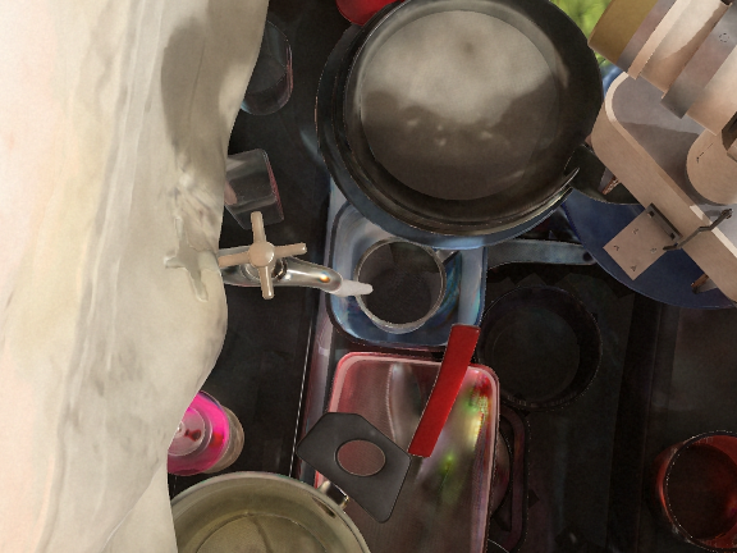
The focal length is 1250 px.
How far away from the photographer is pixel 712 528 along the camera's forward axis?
3.372 feet

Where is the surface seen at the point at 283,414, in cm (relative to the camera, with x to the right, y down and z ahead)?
(-7.2, 11.6, 105.8)

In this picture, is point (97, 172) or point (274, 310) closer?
point (97, 172)

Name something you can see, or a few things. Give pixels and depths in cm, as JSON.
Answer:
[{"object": "black round container", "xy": [586, 365], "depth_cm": 113.4}, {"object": "dark red mug", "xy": [705, 503], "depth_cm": 103.1}, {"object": "red handled utensil", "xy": [442, 408], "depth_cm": 103.4}, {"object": "aluminium pot", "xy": [207, 516], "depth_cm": 91.2}]

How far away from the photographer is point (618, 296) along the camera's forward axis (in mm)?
1167

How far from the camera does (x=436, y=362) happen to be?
1.044 metres

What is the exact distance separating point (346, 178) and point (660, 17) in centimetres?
50.8

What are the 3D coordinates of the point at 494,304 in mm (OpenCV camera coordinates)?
(112, 25, 1118)

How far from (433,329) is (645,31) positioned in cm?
60.4

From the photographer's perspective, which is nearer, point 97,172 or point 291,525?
point 97,172

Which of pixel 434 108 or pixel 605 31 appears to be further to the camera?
pixel 434 108

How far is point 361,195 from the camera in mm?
1025

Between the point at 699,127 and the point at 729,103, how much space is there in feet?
0.506

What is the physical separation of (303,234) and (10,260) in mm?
503

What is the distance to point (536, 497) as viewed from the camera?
3.733ft

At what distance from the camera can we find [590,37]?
56.2 centimetres

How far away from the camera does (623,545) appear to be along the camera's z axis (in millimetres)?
1071

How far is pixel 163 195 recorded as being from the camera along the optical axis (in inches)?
31.80
